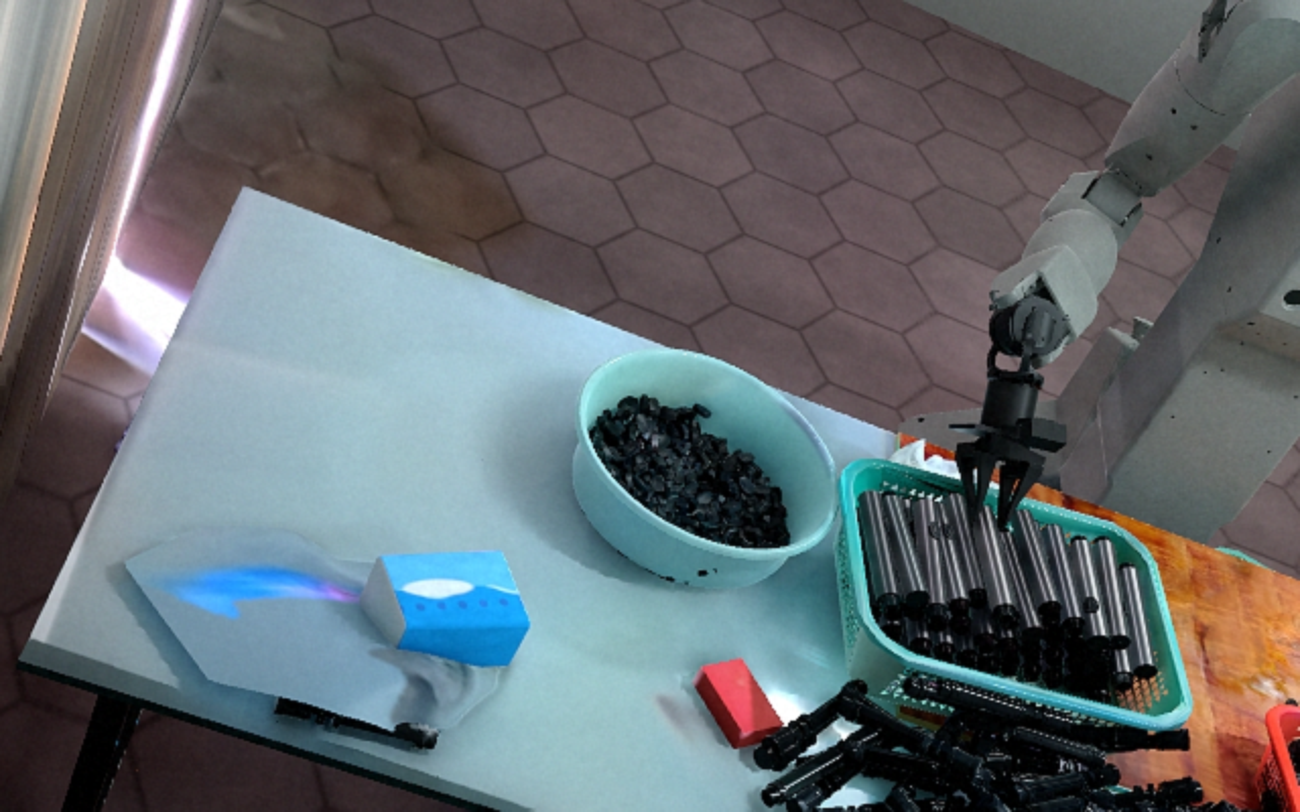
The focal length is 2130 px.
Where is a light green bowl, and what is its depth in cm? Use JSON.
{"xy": [610, 512], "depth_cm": 222.5}
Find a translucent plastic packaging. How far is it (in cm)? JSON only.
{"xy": [303, 622], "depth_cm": 198.2}
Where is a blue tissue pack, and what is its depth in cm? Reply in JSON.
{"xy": [415, 595], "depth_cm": 199.8}
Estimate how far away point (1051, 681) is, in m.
2.333
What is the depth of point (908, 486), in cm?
235.9
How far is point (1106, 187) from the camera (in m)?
2.657
